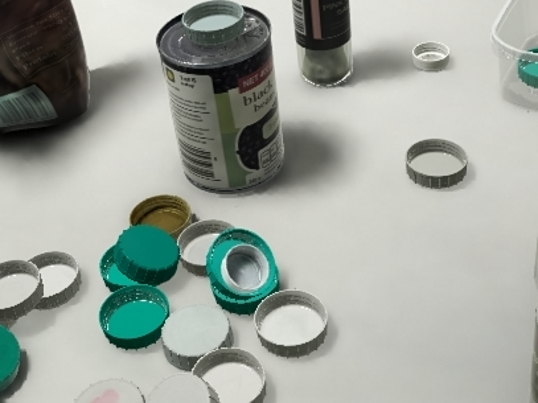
Width of the green cap near (144, 260) please. Answer in cm.
3.8 centimetres

Seen from the camera, which is farther off, the brown pouch near (16, 35) or the green cap near (144, 260)?
the brown pouch

How long would a straight line from the brown pouch near (16, 35) to the tin can near (246, 155) be in cm?
20.3 centimetres

